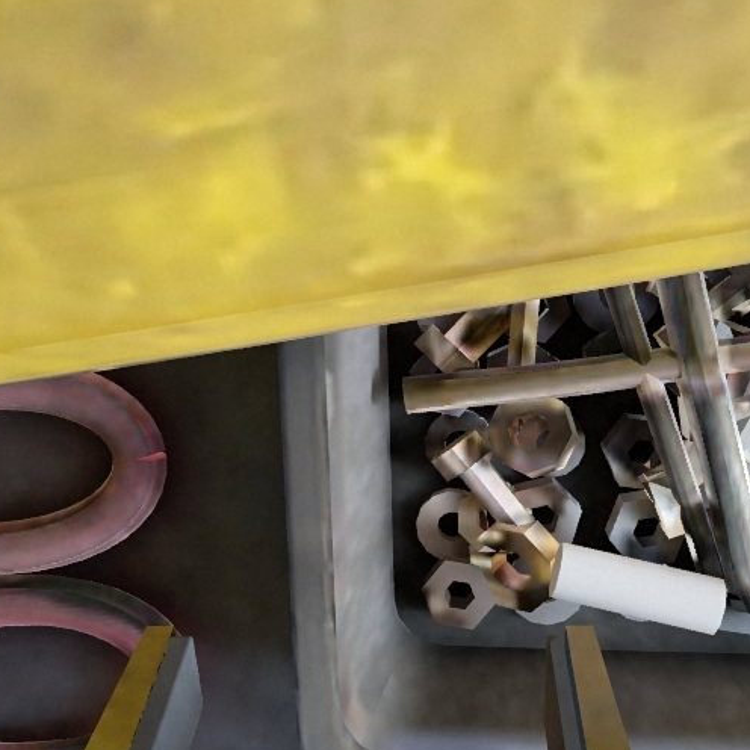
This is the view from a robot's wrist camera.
Prompt: I want to know the distance between the gripper fingertips and the red handled tin snips @ x=52, y=595. No need to be exact.
Response: 12 cm

Prompt: Please report the left/right offset of the point at x=640, y=717 from the gripper. No need to be exact.
Response: right: 5 cm

Prompt: What is the depth gap between the gripper fingertips and the long metal pin @ x=607, y=374, along the approach direction only? No need to be exact.
Response: 7 cm

